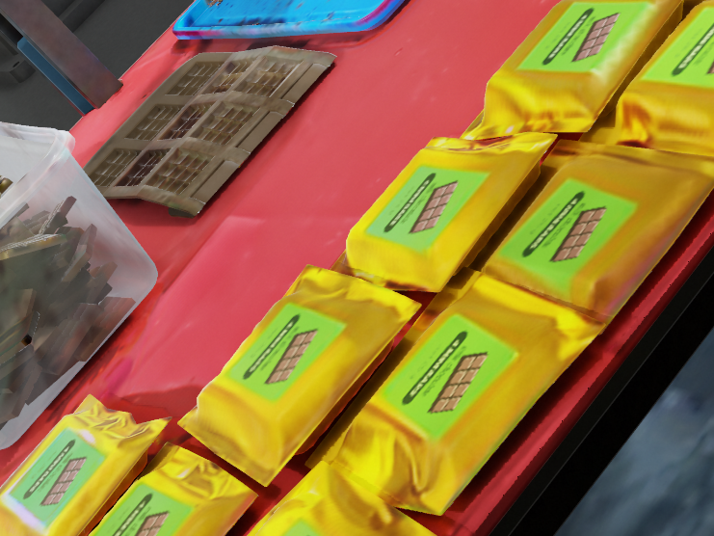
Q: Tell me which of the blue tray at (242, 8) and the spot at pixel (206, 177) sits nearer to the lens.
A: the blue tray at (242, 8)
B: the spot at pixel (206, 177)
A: B
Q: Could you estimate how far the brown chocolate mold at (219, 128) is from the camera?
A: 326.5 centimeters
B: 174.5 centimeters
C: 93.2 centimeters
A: C
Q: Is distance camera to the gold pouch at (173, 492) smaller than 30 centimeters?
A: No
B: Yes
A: A
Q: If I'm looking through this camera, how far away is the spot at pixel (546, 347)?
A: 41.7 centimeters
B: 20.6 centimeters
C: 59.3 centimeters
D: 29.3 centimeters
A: C
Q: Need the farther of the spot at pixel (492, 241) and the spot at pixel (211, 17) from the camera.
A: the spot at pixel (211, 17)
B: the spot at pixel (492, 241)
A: A
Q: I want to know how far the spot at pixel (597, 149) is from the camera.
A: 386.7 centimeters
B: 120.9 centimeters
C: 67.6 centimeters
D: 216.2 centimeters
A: C
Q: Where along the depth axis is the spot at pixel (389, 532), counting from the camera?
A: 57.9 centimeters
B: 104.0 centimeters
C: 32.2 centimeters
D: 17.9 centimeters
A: A
